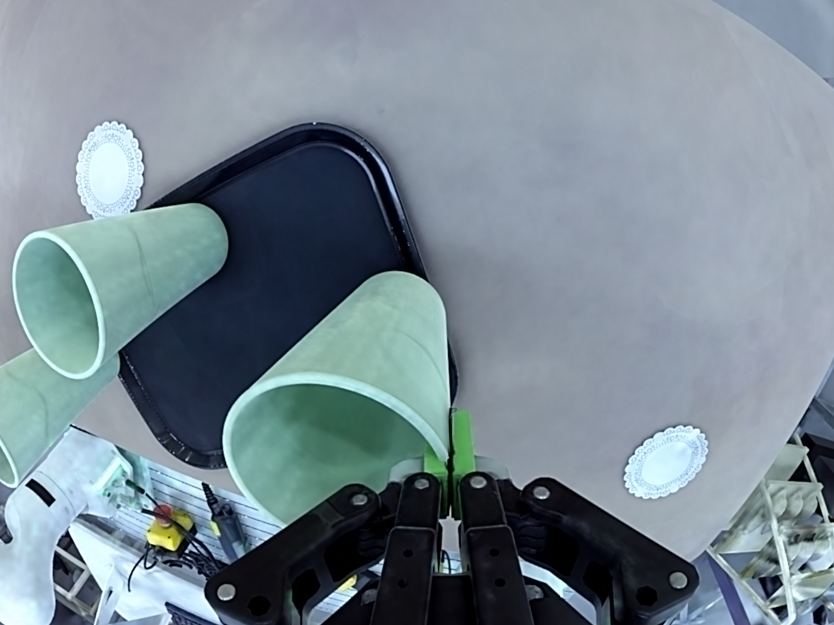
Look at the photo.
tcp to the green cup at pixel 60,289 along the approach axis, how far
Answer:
About 5.3 centimetres
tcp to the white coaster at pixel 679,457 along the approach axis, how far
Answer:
About 15.5 centimetres
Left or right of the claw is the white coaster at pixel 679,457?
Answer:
Right
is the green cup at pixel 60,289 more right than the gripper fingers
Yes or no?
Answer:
No
